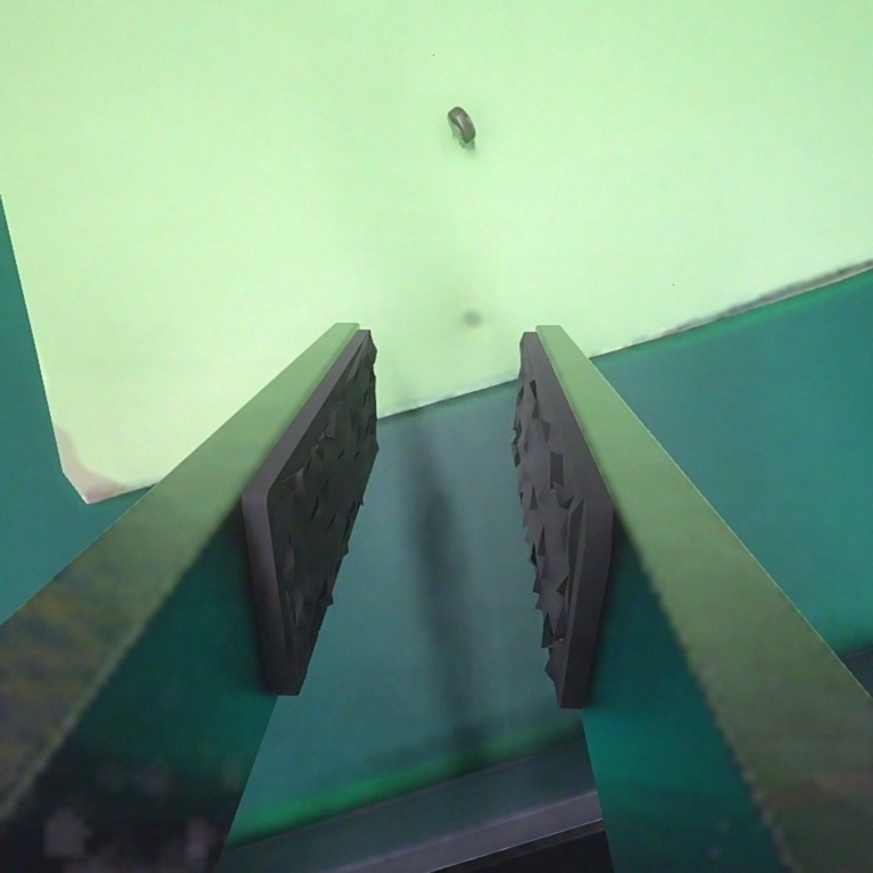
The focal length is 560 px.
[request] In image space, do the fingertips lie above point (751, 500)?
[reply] Yes.
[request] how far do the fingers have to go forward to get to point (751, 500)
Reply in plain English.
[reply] Point (751, 500) lies ahead of the gripper tips, along the gripper axis, by 3.7cm.
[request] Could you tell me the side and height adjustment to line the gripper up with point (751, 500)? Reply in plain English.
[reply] Depth aside, aligning with point (751, 500) needs a move of 7.6cm right and 4.1cm down.
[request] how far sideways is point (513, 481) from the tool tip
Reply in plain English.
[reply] Measured sideways from the fingers, the position of point (513, 481) is 1.6cm right.
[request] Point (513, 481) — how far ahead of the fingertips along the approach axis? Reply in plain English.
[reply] The gripper's remaining advance to be level with point (513, 481) is 4.0cm.
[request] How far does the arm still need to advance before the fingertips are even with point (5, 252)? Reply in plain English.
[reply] Depth-wise, along the approach, point (5, 252) lies in front of the fingers by 7.1cm.
